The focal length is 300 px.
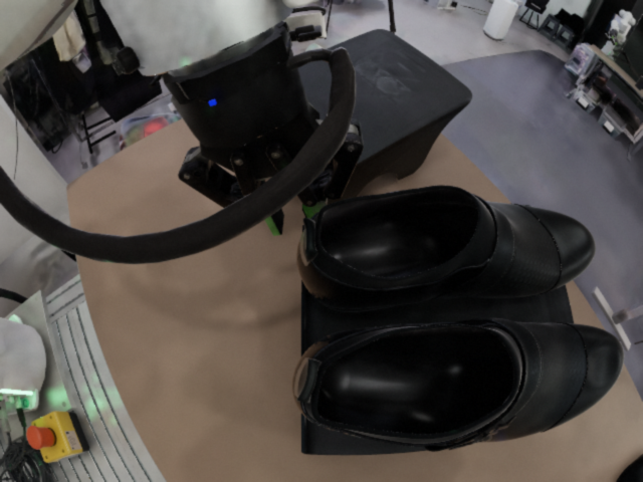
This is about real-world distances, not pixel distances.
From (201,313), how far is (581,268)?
0.382 metres

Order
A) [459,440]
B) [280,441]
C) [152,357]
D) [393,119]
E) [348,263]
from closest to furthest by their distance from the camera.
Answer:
1. [459,440]
2. [348,263]
3. [280,441]
4. [152,357]
5. [393,119]

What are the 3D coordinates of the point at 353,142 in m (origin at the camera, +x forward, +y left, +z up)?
(0.181, -0.020, 0.061)

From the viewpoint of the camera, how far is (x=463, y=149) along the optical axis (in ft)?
5.609

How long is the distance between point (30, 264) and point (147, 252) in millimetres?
1904

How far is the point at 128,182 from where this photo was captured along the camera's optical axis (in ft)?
1.283

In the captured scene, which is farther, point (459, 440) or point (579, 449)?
point (579, 449)

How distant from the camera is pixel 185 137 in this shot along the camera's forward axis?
436 millimetres

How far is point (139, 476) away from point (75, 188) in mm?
475

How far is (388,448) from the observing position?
197 millimetres

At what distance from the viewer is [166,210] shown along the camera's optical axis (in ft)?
1.222

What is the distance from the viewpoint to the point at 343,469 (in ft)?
0.816

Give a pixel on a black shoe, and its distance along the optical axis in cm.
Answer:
[537,366], 12.8 cm

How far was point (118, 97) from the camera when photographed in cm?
124.5

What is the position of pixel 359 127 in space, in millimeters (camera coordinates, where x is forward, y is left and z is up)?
(192, -25, 76)

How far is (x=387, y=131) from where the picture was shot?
0.336 meters

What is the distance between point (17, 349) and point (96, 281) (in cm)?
23.6

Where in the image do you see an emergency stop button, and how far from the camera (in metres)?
[62, 441], 0.269 metres

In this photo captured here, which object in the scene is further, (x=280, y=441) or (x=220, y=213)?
(x=280, y=441)
